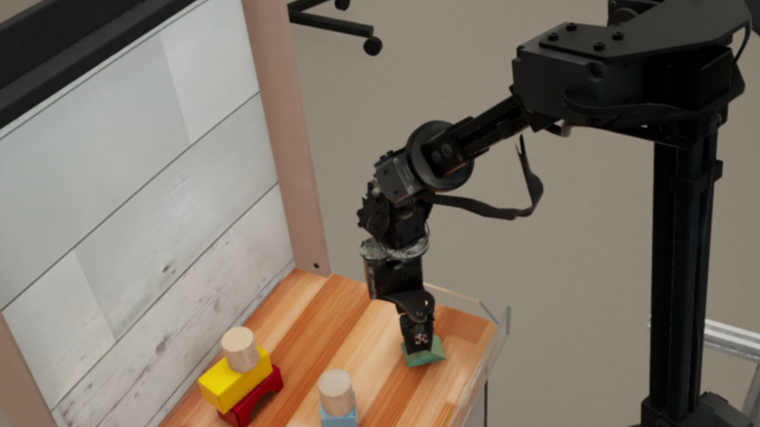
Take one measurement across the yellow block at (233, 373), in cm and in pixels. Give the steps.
Real size ≈ 3.9 cm
Endpoints: (221, 359), (250, 391)
Size in pixels = √((250 − 221)² + (391 − 359)²) = 43 px
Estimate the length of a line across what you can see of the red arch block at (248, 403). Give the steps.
Real size ≈ 6.4 cm
Endpoints: (226, 422), (281, 377)
Size in pixels = √((281 − 226)² + (422 − 377)²) = 71 px
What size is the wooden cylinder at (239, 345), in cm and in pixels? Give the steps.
Real size ≈ 4.0 cm
Endpoints: (234, 328), (247, 371)
Size in pixels = √((247 − 234)² + (371 − 328)²) = 45 px
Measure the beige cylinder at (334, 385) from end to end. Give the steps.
Real size ≈ 4.1 cm
Endpoints: (332, 369), (340, 416)
Size in pixels = √((340 − 332)² + (416 − 369)²) = 48 px
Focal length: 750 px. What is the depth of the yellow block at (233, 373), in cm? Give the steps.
Depth = focal length × real size ÷ size in pixels = 750 × 3.9 ÷ 43 = 68.0 cm
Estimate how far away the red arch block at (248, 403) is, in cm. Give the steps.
Depth = focal length × real size ÷ size in pixels = 750 × 6.4 ÷ 71 = 67.6 cm
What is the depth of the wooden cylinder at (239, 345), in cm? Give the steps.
Depth = focal length × real size ÷ size in pixels = 750 × 4.0 ÷ 45 = 66.7 cm
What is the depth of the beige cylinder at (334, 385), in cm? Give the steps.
Depth = focal length × real size ÷ size in pixels = 750 × 4.1 ÷ 48 = 64.1 cm
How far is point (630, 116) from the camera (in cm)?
31.7
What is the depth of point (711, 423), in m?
0.422
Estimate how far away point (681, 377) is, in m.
0.394
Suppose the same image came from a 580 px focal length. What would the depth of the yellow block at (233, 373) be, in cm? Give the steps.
Depth = focal length × real size ÷ size in pixels = 580 × 3.9 ÷ 43 = 52.6 cm
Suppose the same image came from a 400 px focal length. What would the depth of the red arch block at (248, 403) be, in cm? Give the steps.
Depth = focal length × real size ÷ size in pixels = 400 × 6.4 ÷ 71 = 36.1 cm
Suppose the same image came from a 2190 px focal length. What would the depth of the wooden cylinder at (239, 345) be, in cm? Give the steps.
Depth = focal length × real size ÷ size in pixels = 2190 × 4.0 ÷ 45 = 194.7 cm
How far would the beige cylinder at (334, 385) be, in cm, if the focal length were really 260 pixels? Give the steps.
Depth = focal length × real size ÷ size in pixels = 260 × 4.1 ÷ 48 = 22.2 cm
